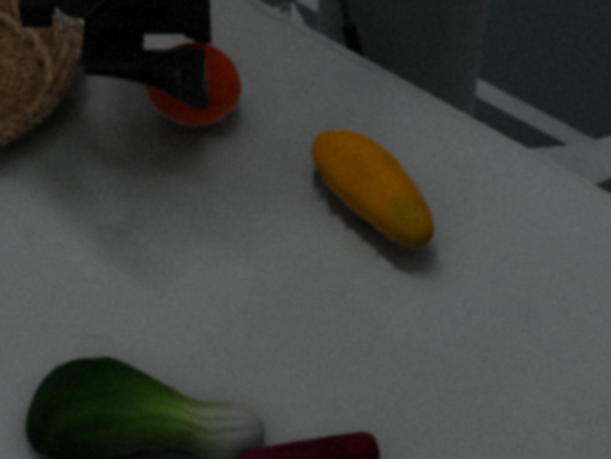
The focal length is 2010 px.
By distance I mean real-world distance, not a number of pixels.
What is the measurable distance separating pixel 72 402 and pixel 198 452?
0.104 metres

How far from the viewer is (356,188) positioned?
5.518ft

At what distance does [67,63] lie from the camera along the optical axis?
5.888 feet

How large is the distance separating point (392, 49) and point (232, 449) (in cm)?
70.1

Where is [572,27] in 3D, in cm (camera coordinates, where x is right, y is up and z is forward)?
(38.5, 29.1, 289.6)

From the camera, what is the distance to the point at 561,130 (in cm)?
266.2

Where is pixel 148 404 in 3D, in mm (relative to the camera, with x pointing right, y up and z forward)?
(-121, -134, 1555)

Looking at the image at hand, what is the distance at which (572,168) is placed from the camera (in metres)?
2.591

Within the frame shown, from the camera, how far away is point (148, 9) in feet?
5.414

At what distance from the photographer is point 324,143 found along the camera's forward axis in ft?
5.613

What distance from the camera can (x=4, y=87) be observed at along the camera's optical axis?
1.793 meters

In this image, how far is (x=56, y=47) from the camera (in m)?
1.814

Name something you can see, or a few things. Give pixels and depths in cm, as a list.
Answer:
- yellow elongated fruit (376, 177): 167.6 cm
- green leafy vegetable (117, 423): 154.6 cm

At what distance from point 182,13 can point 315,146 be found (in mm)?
164
